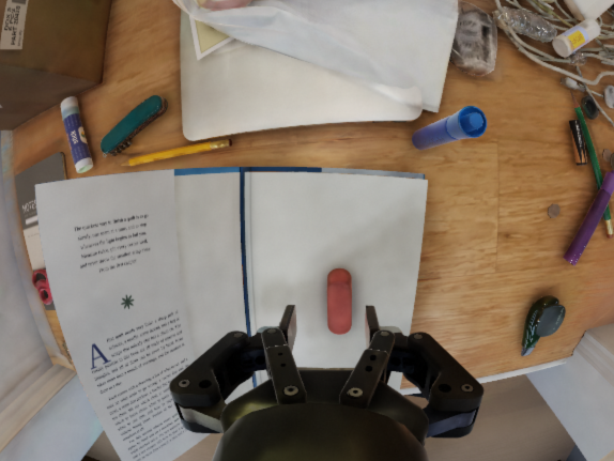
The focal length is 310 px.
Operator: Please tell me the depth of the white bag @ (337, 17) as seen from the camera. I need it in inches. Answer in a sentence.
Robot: The estimated depth of the white bag @ (337, 17) from the camera is 8.4 in.
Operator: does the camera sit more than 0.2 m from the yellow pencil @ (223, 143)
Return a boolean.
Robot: true
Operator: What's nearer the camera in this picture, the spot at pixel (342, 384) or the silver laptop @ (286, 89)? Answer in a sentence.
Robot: Comparing how far the spot at pixel (342, 384) and the silver laptop @ (286, 89) are from the camera, the nearer is the spot at pixel (342, 384).
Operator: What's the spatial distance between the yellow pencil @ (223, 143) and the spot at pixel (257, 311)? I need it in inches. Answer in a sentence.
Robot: The distance of the yellow pencil @ (223, 143) from the spot at pixel (257, 311) is about 6.2 in.
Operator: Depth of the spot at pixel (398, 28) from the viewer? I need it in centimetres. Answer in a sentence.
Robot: The spot at pixel (398, 28) is at a depth of 21.4 cm.
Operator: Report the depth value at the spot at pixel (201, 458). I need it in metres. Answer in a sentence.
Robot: In this image, the depth of the spot at pixel (201, 458) is roughly 1.384 m.
